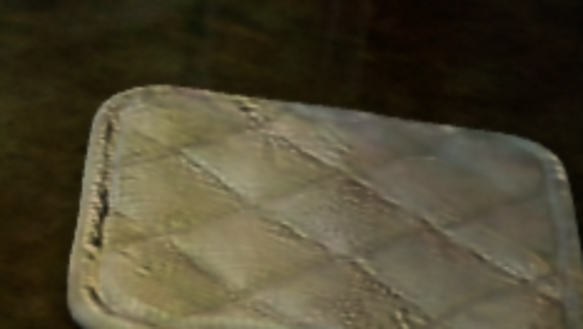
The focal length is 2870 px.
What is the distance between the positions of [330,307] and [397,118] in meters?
0.17

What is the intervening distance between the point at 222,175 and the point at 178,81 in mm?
109

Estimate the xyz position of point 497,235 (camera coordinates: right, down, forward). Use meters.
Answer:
(0.081, 0.028, 1.132)

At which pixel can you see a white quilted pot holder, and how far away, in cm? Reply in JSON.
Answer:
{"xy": [218, 272], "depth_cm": 107.8}

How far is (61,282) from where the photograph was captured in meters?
1.07

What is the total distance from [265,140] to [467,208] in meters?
0.09

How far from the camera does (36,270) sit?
3.543 feet

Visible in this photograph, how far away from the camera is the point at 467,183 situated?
3.822ft

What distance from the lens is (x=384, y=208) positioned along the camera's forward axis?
1.14m

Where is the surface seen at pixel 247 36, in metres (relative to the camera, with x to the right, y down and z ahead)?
(-0.020, -0.058, 1.292)

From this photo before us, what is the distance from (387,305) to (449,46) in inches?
10.57

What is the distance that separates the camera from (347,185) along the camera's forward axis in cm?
115.0

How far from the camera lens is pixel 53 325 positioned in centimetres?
104.7

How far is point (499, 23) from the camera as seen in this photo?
134.7 centimetres

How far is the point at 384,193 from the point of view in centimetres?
115.2
